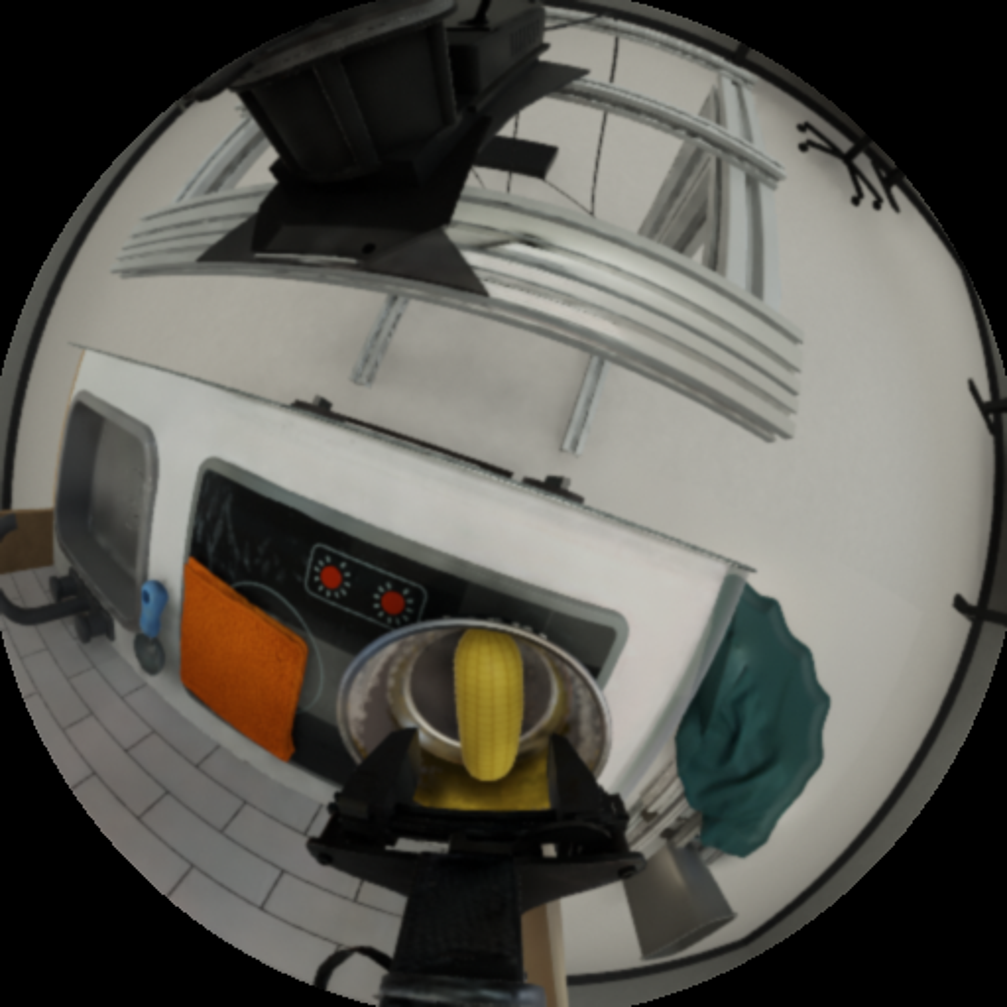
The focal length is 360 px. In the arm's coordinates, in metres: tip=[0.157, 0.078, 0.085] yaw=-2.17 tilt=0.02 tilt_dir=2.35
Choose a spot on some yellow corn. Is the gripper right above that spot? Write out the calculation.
Yellow corn: pixel (478, 714)
Going straight down, the gripper lands at: (483, 738)
Gap right in the image ≈ -0.002 m
Gap up in the image ≈ 0.013 m
Image right, in the arm's axes = (cos(yaw), sin(yaw)) = (cos(-2.17), sin(-2.17)) = (-0.564, -0.826)
Image up, in the arm's axes = (-sin(yaw), cos(yaw)) = (0.826, -0.564)
Move = gap right × image right + gap up × image up = -0.002 × (-0.564, -0.826) + 0.013 × (0.826, -0.564) = (0.012, -0.006) m
Goal = tip + move = (0.157, 0.078) + (0.012, -0.006) = (0.169, 0.072) m
Distance to move = √(0.012² + (-0.006)²) = 0.013 m
Lined up (within 0.02 m)? 0.013 < 0.02, so yes
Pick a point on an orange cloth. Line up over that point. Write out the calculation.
Orange cloth: pixel (244, 651)
Going straight down, the gripper lands at: (483, 738)
Gap right in the image ≈ -0.148 m
Gap up in the image ≈ 0.015 m
Image right, in the arm's axes = (cos(yaw), sin(yaw)) = (cos(-2.17), sin(-2.17)) = (-0.564, -0.826)
Image up, in the arm's axes = (-sin(yaw), cos(yaw)) = (0.826, -0.564)
Move = gap right × image right + gap up × image up = -0.148 × (-0.564, -0.826) + 0.015 × (0.826, -0.564) = (0.096, 0.114) m
Goal = tip + move = (0.157, 0.078) + (0.096, 0.114) = (0.253, 0.192) m
Distance to move = √(0.096² + 0.114²) = 0.149 m
Lined up already (within 0.02 m)? 0.149 ≥ 0.02, so no
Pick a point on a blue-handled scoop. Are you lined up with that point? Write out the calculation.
Blue-handled scoop: pixel (158, 594)
Going straight down, the gripper lands at: (483, 738)
Gap right in the image ≈ -0.233 m
Gap up in the image ≈ 0.042 m
Image right, in the arm's axes = (cos(yaw), sin(yaw)) = (cos(-2.17), sin(-2.17)) = (-0.564, -0.826)
Image up, in the arm's axes = (-sin(yaw), cos(yaw)) = (0.826, -0.564)
Move = gap right × image right + gap up × image up = -0.233 × (-0.564, -0.826) + 0.042 × (0.826, -0.564) = (0.166, 0.169) m
Goal = tip + move = (0.157, 0.078) + (0.166, 0.169) = (0.323, 0.247) m
Distance to move = √(0.166² + 0.169²) = 0.237 m
Lined up (within 0.02 m)? 0.237 ≥ 0.02, so no
